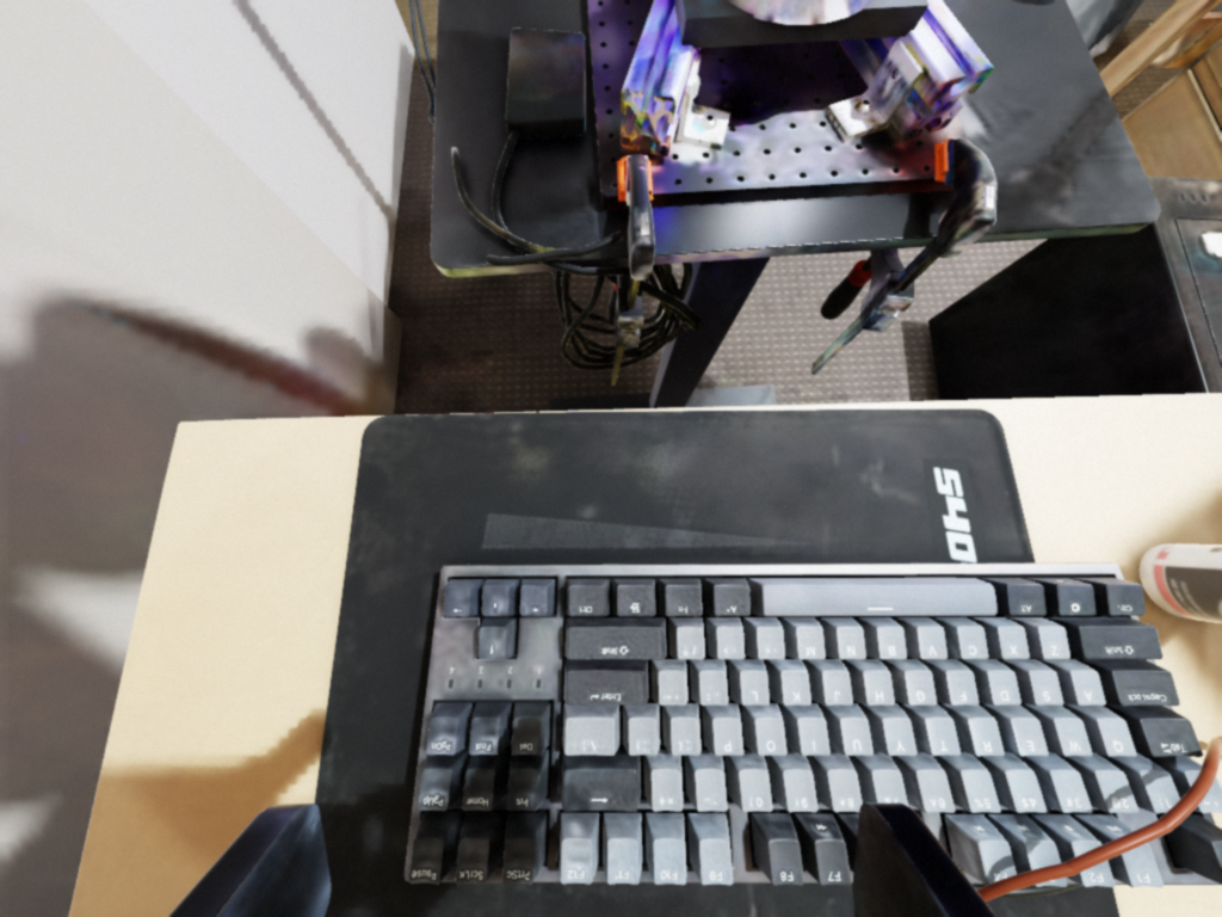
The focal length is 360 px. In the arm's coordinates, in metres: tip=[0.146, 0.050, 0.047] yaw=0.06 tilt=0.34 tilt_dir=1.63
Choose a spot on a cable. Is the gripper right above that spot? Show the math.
Cable: pixel (1215, 744)
Where the gripper would land: (604, 627)
Error right in the image ≈ 0.273 m
Error up in the image ≈ -0.046 m
Image right, in the arm's axes = (cos(yaw), sin(yaw)) = (cos(0.06), sin(0.06)) = (0.998, 0.060)
Image up, in the arm's axes = (-sin(yaw), cos(yaw)) = (-0.060, 0.998)
Move = error right × image right + error up × image up = 0.273 × (0.998, 0.060) + (-0.046) × (-0.060, 0.998) = (0.275, -0.030) m
New position = tip + move = (0.146, 0.050) + (0.275, -0.030) = (0.421, 0.020) m
Distance to move = √(0.275² + (-0.030)²) = 0.277 m
Lined up (within 0.02 m)? 0.277 ≥ 0.02, so no
